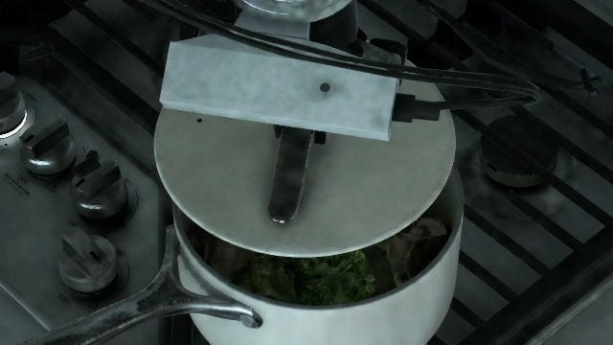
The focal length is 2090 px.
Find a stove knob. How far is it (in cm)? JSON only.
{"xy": [35, 145], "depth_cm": 160.4}
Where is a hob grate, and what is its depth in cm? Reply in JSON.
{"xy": [498, 330], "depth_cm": 149.3}
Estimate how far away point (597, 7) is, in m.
1.780
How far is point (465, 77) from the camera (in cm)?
110.0
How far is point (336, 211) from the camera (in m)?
1.352
